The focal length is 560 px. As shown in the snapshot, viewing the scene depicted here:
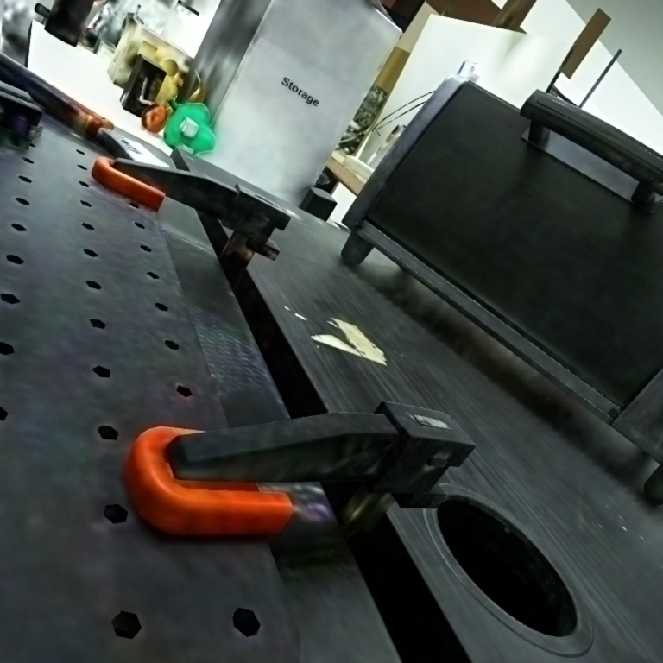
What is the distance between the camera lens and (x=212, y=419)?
0.554 feet

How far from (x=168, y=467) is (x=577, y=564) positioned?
23.6 centimetres

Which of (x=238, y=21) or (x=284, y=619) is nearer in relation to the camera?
(x=284, y=619)

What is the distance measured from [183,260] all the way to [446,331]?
0.34 metres

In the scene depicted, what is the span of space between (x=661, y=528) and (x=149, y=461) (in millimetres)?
424

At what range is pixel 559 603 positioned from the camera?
0.26m

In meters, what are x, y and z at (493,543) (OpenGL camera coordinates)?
(0.083, -0.109, -0.286)

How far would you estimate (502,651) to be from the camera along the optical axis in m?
0.19

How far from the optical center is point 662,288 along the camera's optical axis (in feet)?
1.46

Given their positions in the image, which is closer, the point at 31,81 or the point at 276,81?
the point at 31,81

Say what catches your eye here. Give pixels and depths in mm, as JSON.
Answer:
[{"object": "grey mini oven", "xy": [473, 212], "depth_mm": 509}, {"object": "orange handled clamp", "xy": [230, 206], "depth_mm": 316}]

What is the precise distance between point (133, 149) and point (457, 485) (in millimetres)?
305

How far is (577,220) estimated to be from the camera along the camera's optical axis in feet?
1.56

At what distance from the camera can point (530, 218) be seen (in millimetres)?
489

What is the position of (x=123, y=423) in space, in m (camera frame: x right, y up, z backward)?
(-0.054, -0.024, -0.146)

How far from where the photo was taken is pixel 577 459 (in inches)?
17.51

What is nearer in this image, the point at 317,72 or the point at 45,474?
the point at 45,474

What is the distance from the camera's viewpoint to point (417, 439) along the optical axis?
16.3 centimetres
